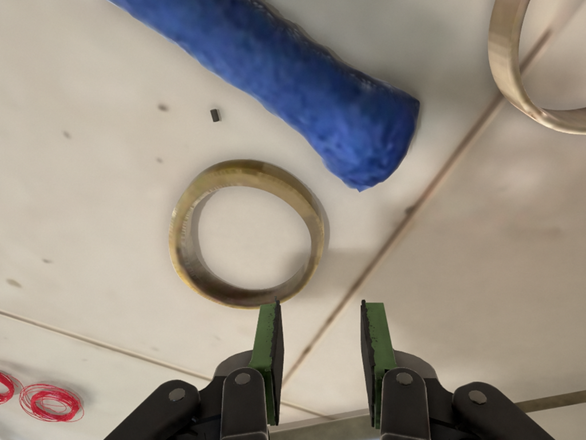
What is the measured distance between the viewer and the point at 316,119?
146 millimetres

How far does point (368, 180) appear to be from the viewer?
0.151 m

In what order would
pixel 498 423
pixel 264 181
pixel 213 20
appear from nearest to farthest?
pixel 498 423 → pixel 213 20 → pixel 264 181

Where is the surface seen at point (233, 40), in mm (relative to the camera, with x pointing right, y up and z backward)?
(-21, 63, -135)

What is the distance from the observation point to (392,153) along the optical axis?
0.143 m

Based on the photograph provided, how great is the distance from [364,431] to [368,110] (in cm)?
23.6

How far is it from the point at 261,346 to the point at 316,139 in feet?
0.259

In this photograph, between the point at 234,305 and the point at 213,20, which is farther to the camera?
the point at 234,305

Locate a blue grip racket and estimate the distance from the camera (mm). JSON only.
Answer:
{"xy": [253, 54], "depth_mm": 137}

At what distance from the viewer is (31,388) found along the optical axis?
0.978 feet

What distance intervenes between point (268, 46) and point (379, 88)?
1.75 inches

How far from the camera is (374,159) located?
144 mm

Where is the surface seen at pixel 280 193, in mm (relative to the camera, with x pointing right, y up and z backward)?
(-6, 12, -184)

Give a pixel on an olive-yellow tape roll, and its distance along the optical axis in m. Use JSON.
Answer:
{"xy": [191, 268], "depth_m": 0.214}

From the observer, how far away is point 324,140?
0.148 metres

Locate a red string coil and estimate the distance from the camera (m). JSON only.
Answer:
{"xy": [51, 416], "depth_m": 0.319}

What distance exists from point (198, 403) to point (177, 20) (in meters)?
0.123

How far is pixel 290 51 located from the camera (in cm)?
13.9

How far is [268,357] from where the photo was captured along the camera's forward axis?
12.3 centimetres

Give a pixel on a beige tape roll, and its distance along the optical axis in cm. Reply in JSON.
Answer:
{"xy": [509, 41], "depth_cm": 13.5}
